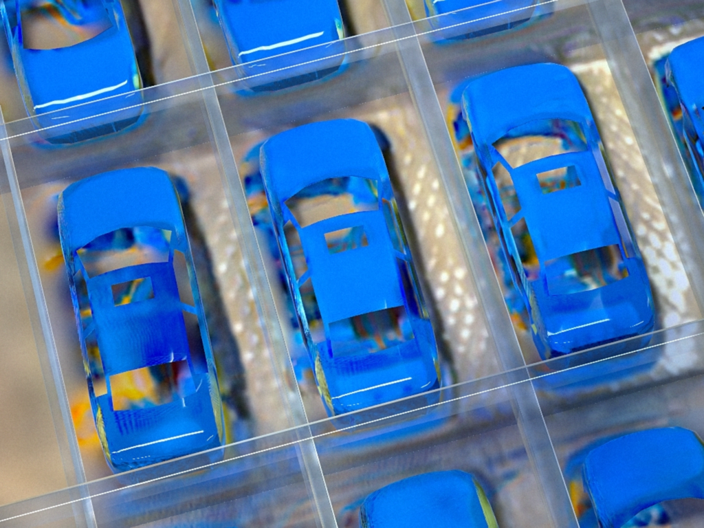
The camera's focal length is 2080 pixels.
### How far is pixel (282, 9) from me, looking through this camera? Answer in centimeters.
83.0 cm

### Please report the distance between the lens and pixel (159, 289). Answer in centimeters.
76.9 cm

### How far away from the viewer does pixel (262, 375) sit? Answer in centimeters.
78.9 cm

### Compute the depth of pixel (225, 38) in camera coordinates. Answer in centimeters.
83.2 cm

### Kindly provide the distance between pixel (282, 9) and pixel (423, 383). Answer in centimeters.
17.0 cm

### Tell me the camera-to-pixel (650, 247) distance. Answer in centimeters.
80.7 cm

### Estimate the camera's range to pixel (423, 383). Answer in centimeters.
76.1 cm

